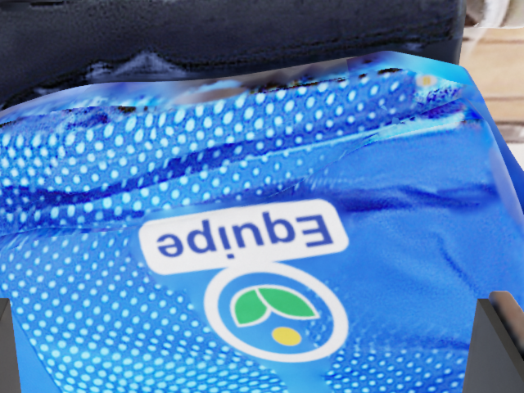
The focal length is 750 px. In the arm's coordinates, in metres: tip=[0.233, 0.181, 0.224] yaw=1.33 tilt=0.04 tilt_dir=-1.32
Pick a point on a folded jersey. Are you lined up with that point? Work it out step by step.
Folded jersey: pixel (3, 153)
Where the gripper would land: (240, 21)
Error right in the image ≈ -0.107 m
Error up in the image ≈ -0.049 m
Image right, in the arm's axes = (cos(yaw), sin(yaw)) = (cos(1.33), sin(1.33)) = (0.238, 0.971)
Image up, in the arm's axes = (-sin(yaw), cos(yaw)) = (-0.971, 0.238)
Move = error right × image right + error up × image up = -0.107 × (0.238, 0.971) + (-0.049) × (-0.971, 0.238) = (0.022, -0.116) m
Goal = tip + move = (0.233, 0.181) + (0.022, -0.116) = (0.255, 0.065) m
Distance to move = √(0.022² + (-0.116)²) = 0.118 m
Lined up (within 0.02 m)? 0.118 ≥ 0.02, so no
